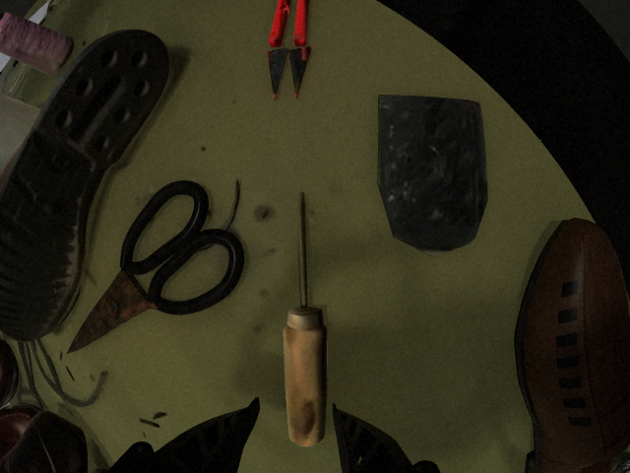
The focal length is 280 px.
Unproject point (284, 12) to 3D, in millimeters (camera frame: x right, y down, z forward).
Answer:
(-20, -152, 147)

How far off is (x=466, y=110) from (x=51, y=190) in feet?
0.86

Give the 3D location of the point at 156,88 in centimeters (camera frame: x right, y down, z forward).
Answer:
(-10.5, -9.8, 14.7)

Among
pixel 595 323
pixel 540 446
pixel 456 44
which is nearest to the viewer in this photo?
pixel 595 323

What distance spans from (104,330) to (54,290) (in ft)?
0.17

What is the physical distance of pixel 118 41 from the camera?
105 millimetres

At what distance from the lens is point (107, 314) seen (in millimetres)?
158

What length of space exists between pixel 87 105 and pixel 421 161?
197mm

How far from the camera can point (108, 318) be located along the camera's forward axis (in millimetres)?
158

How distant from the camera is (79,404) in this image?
171 mm

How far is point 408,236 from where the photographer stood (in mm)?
144

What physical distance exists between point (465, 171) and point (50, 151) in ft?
0.82

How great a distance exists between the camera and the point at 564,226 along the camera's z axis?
0.381ft

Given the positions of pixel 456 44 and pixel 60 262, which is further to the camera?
pixel 456 44

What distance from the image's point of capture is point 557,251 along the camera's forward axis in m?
0.11

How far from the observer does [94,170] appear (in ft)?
0.48
